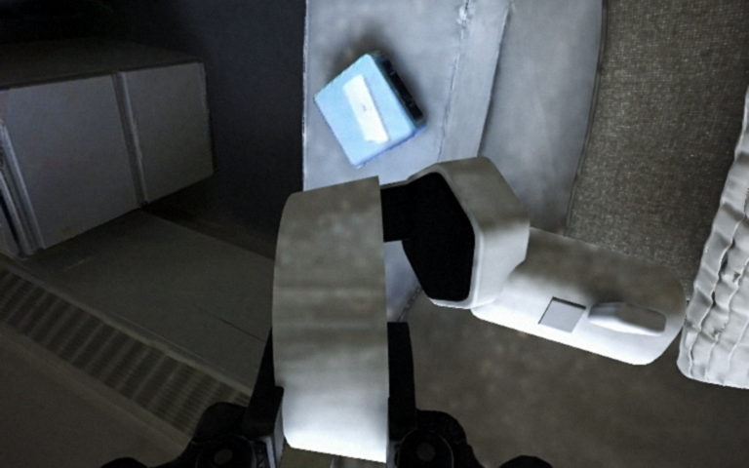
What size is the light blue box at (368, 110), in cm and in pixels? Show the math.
Real span ≈ 12.1 cm
Edges: (345, 70), (392, 149)
Span in the image = √((392 - 345)² + (149 - 70)²) = 92 px
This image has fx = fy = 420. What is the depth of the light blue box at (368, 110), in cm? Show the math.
Distance = focal length × real span / span in the image = 420 × 12.1 / 92 = 55.2 cm
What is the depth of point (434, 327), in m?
0.639
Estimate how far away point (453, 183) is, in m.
0.124
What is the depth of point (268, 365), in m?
0.111
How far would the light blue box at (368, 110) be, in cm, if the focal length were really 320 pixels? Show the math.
Distance = focal length × real span / span in the image = 320 × 12.1 / 92 = 42.1 cm
